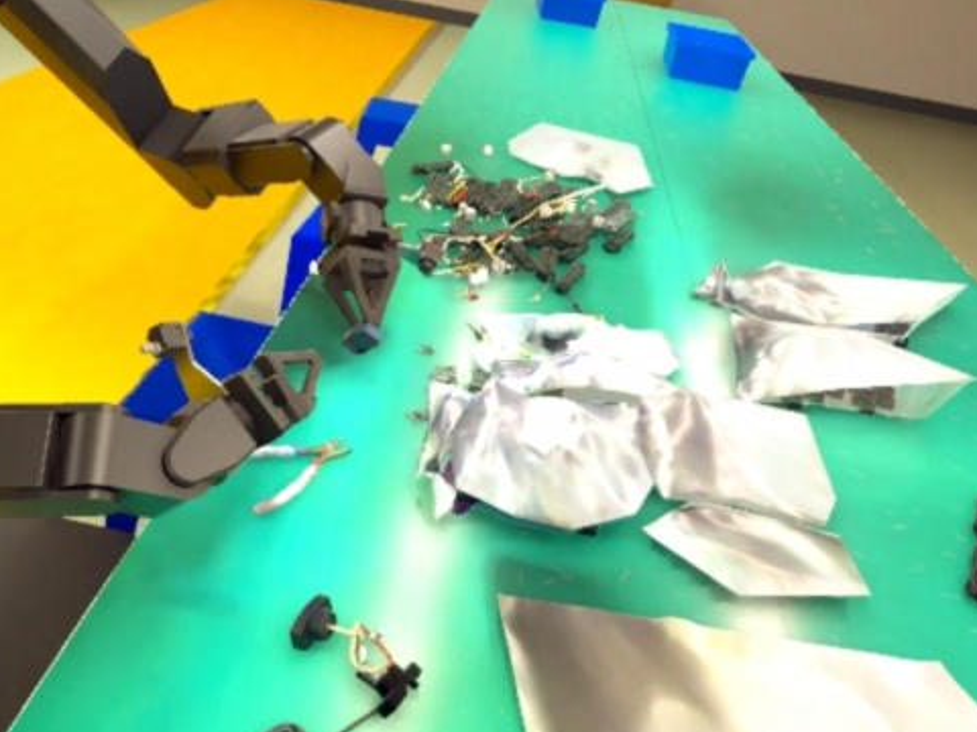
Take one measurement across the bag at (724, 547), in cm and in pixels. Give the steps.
Real size: about 23.4 cm
Endpoints: (643, 527), (864, 584)
Size in pixels = sqrt((864 - 643)^2 + (584 - 527)^2) = 228 px
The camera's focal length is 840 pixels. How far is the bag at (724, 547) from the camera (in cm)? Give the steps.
Depth = focal length * real size / size in pixels = 840 * 23.4 / 228 = 86.2 cm
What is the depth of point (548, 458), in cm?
94.7
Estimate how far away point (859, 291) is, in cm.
159.0
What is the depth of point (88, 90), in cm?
103.2
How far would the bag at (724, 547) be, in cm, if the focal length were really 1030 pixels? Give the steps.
Depth = focal length * real size / size in pixels = 1030 * 23.4 / 228 = 105.7 cm
